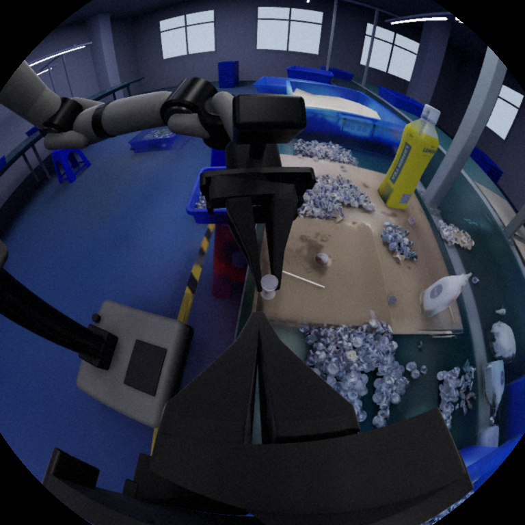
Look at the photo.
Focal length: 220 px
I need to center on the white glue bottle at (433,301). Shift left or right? right
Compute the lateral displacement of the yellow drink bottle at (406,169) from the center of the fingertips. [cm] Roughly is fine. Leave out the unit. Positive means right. 28
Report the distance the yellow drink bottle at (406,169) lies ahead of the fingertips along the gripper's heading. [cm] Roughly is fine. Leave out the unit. 27
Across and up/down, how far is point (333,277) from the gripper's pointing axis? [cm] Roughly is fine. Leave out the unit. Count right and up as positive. 10, -7
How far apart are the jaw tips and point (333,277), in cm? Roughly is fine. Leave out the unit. 20
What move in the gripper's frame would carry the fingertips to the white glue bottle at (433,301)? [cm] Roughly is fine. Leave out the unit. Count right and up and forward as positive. 25, -8, 10
